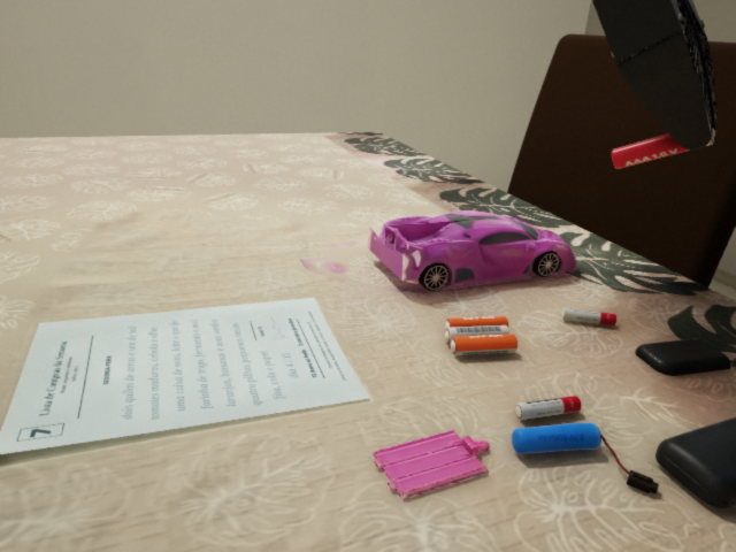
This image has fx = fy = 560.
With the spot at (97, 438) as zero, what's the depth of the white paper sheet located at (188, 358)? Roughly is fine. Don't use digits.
Eight centimetres.
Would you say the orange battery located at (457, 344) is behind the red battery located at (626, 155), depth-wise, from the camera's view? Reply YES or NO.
YES.
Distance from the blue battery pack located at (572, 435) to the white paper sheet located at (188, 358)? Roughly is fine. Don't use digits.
Twenty-six centimetres.
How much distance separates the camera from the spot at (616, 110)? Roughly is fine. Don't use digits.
One hundred two centimetres.
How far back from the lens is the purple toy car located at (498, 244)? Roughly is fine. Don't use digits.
Fifty-four centimetres.
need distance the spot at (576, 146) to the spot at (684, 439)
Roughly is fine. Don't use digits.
Eighty-six centimetres.
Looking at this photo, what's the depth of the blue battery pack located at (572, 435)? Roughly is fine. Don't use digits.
Thirty-three centimetres.
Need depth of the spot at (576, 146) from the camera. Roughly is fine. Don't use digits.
One hundred eight centimetres.
